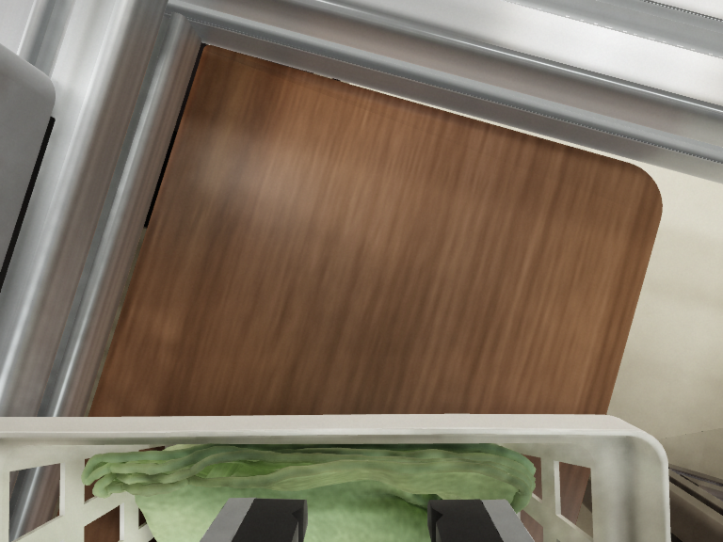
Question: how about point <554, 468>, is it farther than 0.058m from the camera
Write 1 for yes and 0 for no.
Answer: 1

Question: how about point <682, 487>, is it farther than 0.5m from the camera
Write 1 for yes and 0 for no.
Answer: 0

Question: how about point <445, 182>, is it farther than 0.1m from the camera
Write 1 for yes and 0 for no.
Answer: 1

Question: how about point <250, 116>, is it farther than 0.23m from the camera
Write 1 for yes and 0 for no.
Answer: 0

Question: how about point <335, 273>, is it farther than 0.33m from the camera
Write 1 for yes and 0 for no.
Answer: 0

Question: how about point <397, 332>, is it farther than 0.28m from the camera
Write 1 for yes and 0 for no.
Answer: 0

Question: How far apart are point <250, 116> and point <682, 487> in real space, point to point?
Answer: approx. 0.279m

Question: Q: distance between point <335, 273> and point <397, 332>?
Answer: approx. 0.030m

